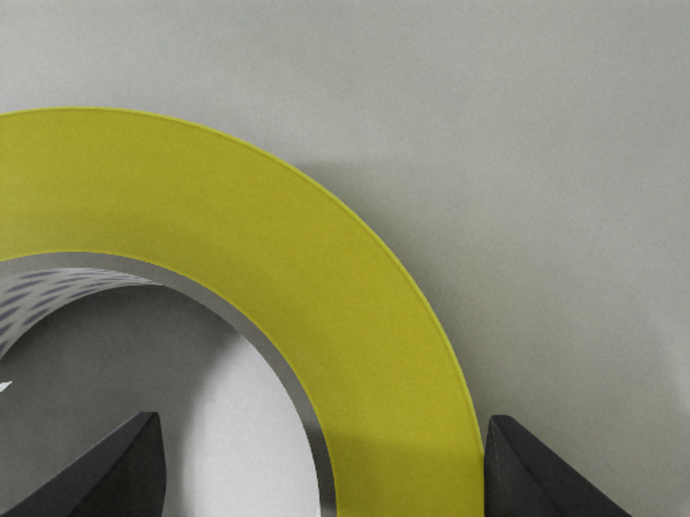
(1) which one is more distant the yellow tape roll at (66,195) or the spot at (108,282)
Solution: the spot at (108,282)
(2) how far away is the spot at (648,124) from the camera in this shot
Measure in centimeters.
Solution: ~16.8 cm
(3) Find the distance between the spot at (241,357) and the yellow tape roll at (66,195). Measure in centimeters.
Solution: ~5.9 cm
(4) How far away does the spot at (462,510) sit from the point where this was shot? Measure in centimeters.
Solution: ~11.3 cm
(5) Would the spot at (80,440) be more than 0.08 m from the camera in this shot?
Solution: yes
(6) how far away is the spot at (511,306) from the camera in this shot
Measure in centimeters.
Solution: ~16.4 cm
